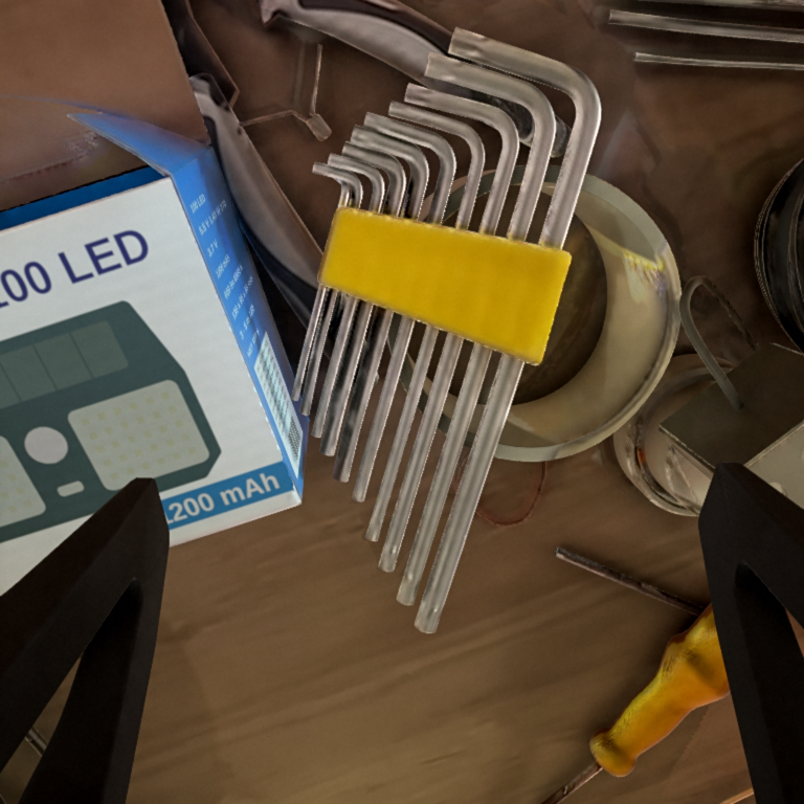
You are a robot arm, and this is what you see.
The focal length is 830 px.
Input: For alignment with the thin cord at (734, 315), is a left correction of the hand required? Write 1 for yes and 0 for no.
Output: 0
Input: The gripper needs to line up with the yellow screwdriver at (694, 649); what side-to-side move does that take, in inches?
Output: Just about 4.1 inches right.
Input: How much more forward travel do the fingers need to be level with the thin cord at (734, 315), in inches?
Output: About 5.7 inches along the axis.
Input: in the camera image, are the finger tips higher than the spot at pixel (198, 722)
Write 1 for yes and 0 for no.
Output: 1.
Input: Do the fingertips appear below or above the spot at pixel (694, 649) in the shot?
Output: In the shot, the fingertips are above the spot at pixel (694, 649).
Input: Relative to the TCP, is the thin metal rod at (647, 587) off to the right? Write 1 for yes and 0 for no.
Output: 1
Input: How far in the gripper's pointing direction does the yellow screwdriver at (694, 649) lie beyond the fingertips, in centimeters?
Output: 8.6 centimeters along the approach axis.
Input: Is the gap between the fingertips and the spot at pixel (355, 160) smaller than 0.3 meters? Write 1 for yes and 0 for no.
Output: 1
